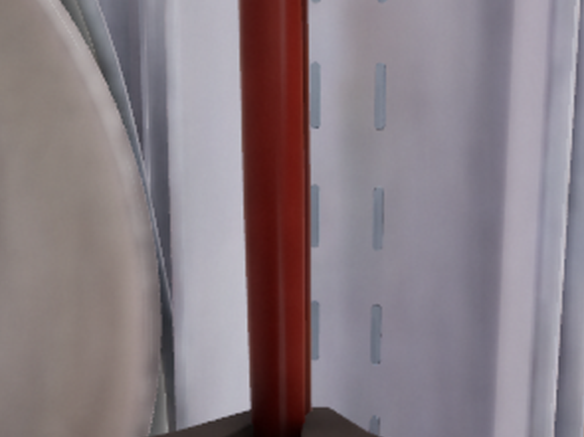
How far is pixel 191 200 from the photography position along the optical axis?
123 millimetres

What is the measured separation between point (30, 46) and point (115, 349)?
0.054m

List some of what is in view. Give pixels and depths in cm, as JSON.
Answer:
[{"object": "chopstick", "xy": [268, 299], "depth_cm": 8.3}]

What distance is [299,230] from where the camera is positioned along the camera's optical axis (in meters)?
0.083

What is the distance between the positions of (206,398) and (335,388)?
4.3 cm

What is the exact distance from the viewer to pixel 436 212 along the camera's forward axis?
15.7cm

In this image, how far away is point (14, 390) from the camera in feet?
0.515

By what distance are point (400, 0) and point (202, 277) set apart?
0.223 feet

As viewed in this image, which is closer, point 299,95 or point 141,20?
point 299,95

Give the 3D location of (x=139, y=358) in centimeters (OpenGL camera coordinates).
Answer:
(-2.6, -2.4, -13.4)

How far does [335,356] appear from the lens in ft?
0.549

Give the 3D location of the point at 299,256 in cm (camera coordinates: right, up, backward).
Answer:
(0.1, -0.4, -8.3)

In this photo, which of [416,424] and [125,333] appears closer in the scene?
[125,333]

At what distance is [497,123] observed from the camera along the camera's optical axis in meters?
0.148

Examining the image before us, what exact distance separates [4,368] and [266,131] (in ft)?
0.335

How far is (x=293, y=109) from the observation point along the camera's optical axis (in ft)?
0.262

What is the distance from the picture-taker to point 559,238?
108mm
